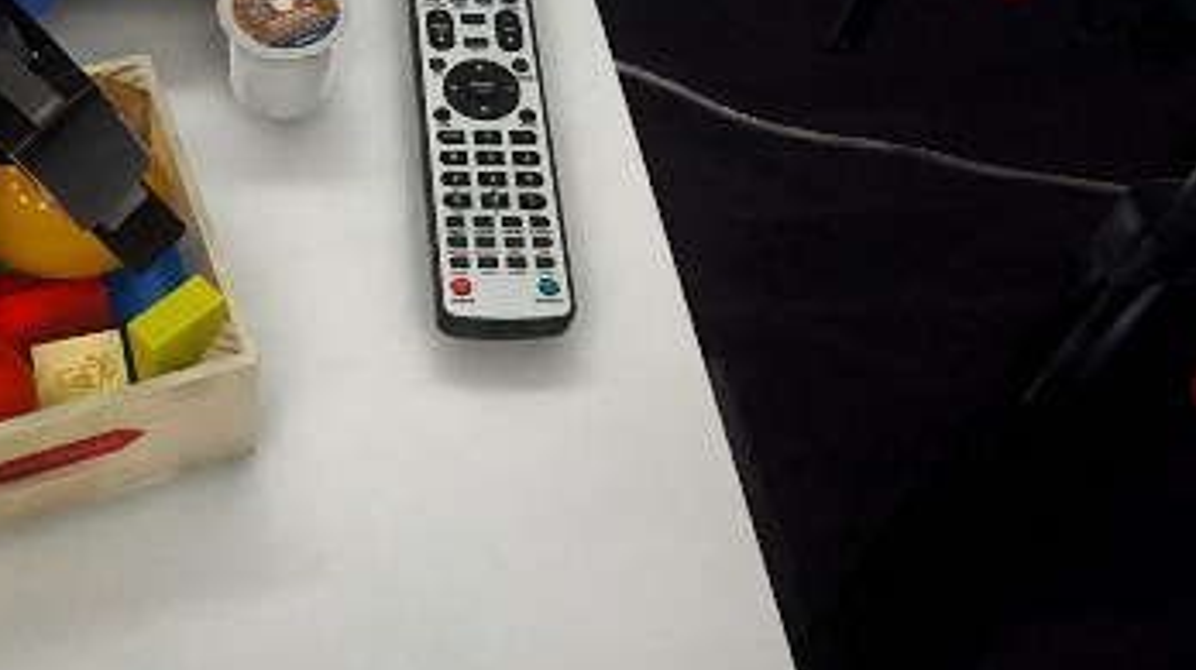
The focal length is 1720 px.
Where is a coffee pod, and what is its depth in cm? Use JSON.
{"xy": [293, 22], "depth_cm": 64.7}
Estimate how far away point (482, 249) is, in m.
0.618
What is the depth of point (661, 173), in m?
1.630
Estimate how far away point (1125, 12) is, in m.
1.827
